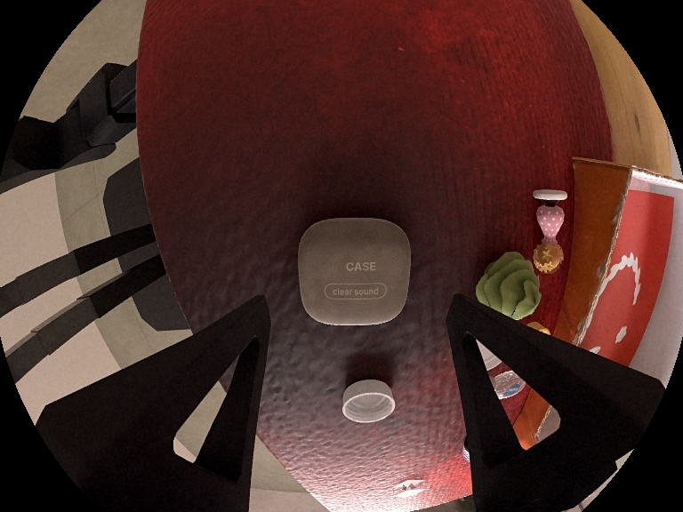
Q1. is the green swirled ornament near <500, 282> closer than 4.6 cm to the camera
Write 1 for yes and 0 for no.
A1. 0

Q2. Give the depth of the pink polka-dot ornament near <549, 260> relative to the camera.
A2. 10.3 cm.

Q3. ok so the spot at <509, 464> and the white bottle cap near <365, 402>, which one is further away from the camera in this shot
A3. The white bottle cap near <365, 402>.

